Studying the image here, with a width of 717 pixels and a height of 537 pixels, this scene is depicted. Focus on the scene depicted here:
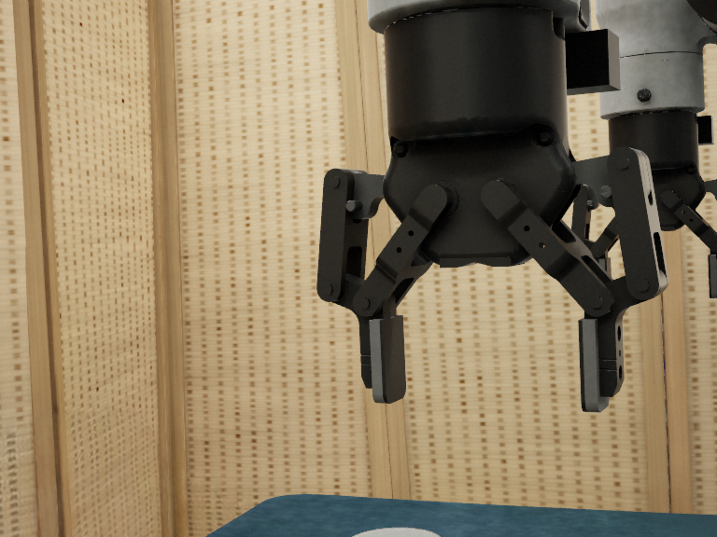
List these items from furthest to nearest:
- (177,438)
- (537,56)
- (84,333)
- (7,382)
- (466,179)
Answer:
(177,438) > (84,333) > (7,382) > (466,179) > (537,56)

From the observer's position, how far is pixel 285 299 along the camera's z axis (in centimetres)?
186.8

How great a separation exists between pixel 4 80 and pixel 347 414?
2.853ft

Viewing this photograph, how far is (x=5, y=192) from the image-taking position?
136.7 centimetres

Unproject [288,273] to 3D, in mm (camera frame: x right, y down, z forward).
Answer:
(-135, 10, 1864)

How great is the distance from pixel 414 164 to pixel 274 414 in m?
1.521

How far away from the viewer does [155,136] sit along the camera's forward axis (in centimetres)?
188.6

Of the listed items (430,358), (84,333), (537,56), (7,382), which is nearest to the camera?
(537,56)

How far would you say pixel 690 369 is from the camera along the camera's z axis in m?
1.655

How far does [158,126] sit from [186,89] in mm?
93

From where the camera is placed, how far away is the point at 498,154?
0.394 meters

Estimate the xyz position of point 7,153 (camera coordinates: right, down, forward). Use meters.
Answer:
(-0.496, -0.163, 1.369)

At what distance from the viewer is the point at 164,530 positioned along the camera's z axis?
1.904 metres

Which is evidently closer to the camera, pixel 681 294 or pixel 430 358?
pixel 681 294

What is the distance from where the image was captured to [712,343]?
1647 millimetres

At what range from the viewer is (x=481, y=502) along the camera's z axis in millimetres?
1780

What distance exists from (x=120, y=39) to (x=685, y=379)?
115.9cm

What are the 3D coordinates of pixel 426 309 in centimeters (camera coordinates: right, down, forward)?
(12.5, 7.7, 179.3)

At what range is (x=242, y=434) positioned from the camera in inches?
74.84

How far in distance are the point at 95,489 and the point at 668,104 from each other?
3.771 ft

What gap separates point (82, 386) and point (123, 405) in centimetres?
18.8

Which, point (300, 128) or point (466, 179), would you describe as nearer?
point (466, 179)

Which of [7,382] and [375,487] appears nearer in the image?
[7,382]
